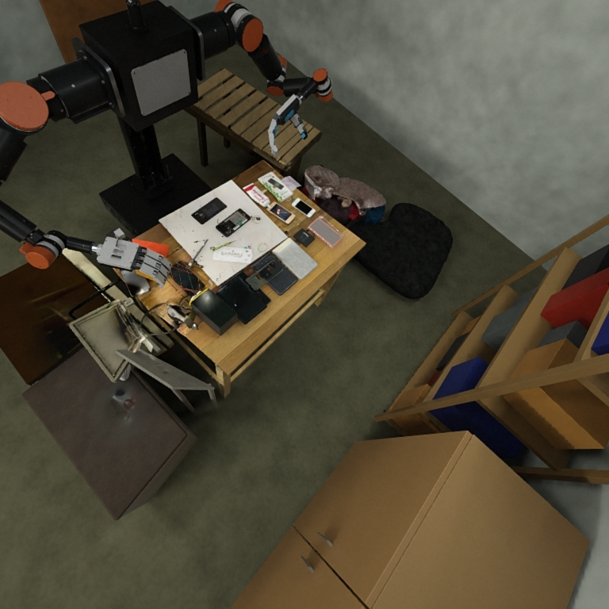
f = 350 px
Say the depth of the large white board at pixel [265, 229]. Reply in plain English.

I'd say 161 centimetres.

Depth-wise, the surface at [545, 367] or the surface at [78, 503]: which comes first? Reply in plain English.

It looks like the surface at [545, 367] is nearer.

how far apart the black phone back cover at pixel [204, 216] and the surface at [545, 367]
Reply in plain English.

About 147 centimetres, straight-line.

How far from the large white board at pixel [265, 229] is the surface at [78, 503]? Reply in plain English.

It's about 161 centimetres.

